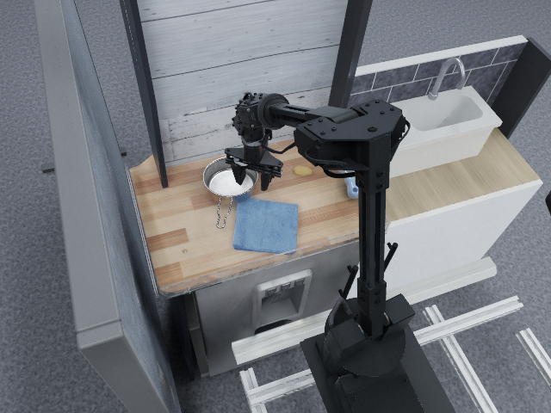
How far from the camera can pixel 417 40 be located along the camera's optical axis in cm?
217.9

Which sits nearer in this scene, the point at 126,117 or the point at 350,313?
the point at 350,313

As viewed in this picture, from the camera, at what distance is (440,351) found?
1339 millimetres

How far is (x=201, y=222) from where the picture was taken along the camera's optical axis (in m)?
0.829

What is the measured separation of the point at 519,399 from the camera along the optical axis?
1.274 meters

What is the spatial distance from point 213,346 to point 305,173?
45.3 centimetres

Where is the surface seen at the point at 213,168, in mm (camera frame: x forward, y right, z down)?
(880, -113, -70)

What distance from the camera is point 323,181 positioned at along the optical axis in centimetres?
89.7

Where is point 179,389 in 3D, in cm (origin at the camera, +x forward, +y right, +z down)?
(124.1, -24.9, 47.4)

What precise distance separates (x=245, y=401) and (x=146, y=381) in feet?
2.312

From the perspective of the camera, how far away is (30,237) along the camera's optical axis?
147.6 cm

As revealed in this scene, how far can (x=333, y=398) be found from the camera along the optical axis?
0.665 metres

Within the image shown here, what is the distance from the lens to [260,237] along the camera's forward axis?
810 mm

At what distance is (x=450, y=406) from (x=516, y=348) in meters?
0.823

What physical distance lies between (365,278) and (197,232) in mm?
359

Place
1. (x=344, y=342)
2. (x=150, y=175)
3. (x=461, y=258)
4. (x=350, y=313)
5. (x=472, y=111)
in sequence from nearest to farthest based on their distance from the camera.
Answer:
(x=344, y=342) → (x=350, y=313) → (x=150, y=175) → (x=472, y=111) → (x=461, y=258)

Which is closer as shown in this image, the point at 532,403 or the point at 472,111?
the point at 472,111
